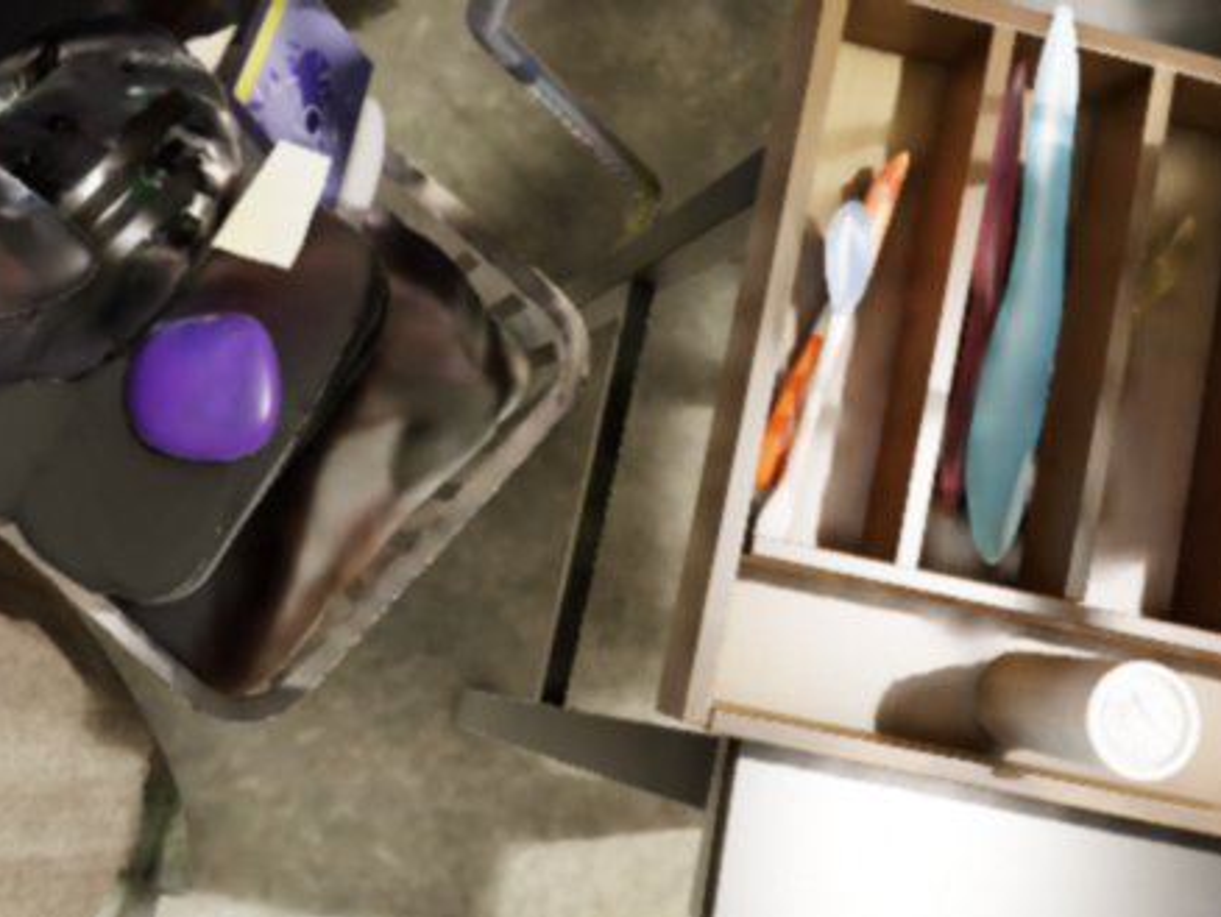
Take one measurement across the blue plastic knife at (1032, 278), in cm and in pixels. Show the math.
Actual size ~ 20.6 cm
Opposite edges: (981, 556), (1075, 53)
Size in pixels = sqrt((1075 - 981)**2 + (556 - 53)**2) = 512 px
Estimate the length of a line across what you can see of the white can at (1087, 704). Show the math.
Actual size ~ 3.8 cm
Opposite edges: (1082, 763), (1091, 658)
Size in pixels = sqrt((1091 - 1082)**2 + (763 - 658)**2) = 105 px
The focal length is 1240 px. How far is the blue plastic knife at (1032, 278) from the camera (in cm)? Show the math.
Distance from the camera = focal length * actual size / size in pixels = 1240 * 20.6 / 512 = 49.9 cm
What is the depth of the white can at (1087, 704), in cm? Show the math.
Distance from the camera = focal length * actual size / size in pixels = 1240 * 3.8 / 105 = 44.9 cm
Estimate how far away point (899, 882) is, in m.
0.51
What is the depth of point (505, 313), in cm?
121.1
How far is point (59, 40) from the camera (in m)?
0.77
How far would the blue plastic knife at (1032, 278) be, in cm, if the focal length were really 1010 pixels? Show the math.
Distance from the camera = focal length * actual size / size in pixels = 1010 * 20.6 / 512 = 40.6 cm
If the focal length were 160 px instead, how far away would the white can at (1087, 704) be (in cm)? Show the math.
Distance from the camera = focal length * actual size / size in pixels = 160 * 3.8 / 105 = 5.8 cm
